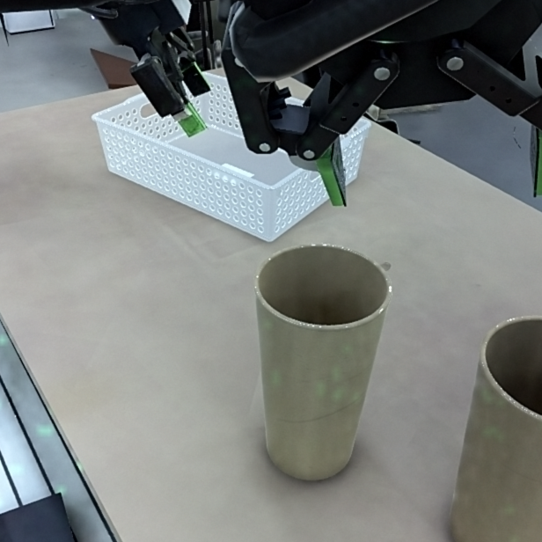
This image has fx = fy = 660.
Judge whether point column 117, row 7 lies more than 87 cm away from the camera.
no
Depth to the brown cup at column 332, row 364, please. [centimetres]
40.2 cm
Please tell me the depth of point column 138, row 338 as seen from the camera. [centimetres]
60.5 cm
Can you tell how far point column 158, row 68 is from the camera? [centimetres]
65.1 cm
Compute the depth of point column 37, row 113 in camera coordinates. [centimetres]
100.0 cm
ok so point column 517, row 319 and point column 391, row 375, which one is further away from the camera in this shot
point column 391, row 375
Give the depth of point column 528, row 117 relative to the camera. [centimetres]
24.5 cm
